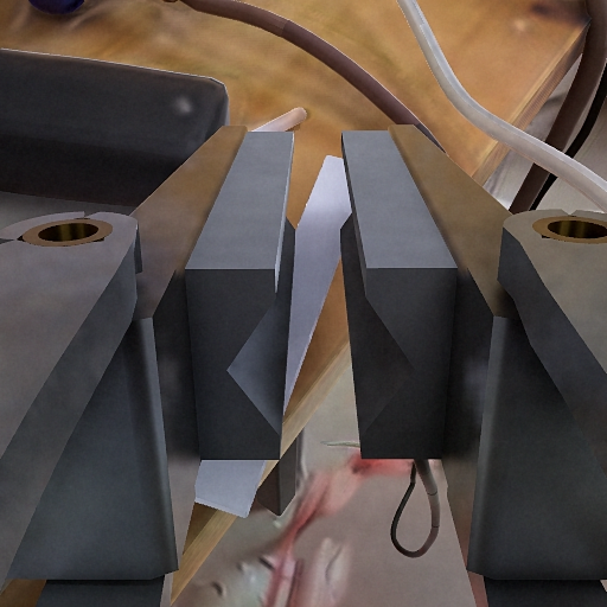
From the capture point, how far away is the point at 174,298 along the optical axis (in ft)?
0.18

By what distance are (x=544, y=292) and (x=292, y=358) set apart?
0.07 metres

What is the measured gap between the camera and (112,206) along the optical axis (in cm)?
14.5

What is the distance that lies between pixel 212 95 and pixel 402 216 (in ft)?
0.26

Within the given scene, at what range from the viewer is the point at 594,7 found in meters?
0.18

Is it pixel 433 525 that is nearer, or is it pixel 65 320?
pixel 65 320

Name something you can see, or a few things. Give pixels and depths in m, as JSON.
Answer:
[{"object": "dark power cable", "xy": [383, 103], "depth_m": 0.156}]

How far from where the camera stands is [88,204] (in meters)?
0.14

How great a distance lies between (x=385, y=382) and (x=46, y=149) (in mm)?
94

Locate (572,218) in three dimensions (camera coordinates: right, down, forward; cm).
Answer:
(1.9, -0.6, 5.1)

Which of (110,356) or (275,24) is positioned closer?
(110,356)

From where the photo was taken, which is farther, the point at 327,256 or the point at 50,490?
the point at 327,256

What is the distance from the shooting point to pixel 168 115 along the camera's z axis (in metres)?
0.14

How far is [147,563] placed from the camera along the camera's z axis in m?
0.06

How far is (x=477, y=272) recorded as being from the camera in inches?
2.14

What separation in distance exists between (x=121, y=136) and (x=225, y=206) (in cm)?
6.4

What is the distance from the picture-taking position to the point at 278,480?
2.354 feet

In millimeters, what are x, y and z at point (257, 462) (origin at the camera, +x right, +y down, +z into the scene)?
(-6, 22, 101)
